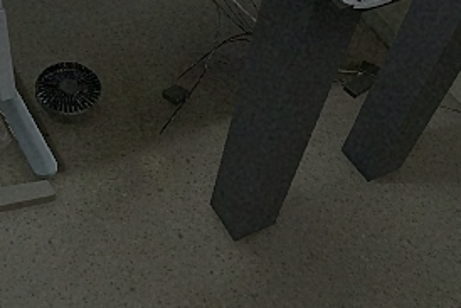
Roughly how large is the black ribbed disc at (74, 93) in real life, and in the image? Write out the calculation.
True size: about 20.3 cm
Edges: (35, 93), (100, 93)
Apparent size = 100 - 35 = 65 px
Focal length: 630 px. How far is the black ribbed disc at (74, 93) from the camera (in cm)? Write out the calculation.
Distance = focal length * true size / apparent size = 630 * 20.3 / 65 = 196.8 cm
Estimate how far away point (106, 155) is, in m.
1.919
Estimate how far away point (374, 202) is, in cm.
191.7
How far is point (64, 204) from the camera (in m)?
1.788
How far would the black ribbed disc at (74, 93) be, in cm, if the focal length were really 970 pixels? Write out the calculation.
Distance = focal length * true size / apparent size = 970 * 20.3 / 65 = 302.9 cm
